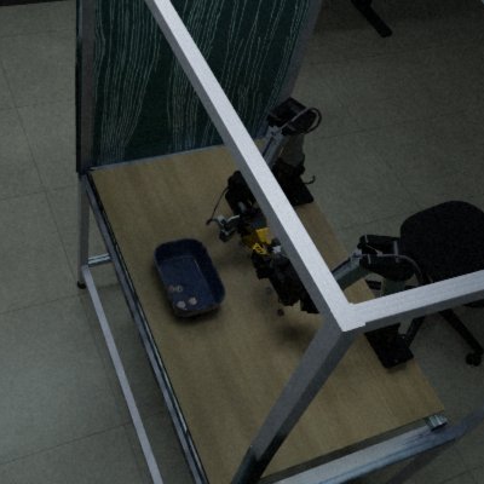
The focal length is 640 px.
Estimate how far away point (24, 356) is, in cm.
251.6
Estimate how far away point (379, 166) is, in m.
3.470
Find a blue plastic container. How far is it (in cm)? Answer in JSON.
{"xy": [195, 275], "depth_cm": 194.0}
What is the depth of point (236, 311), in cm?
188.8
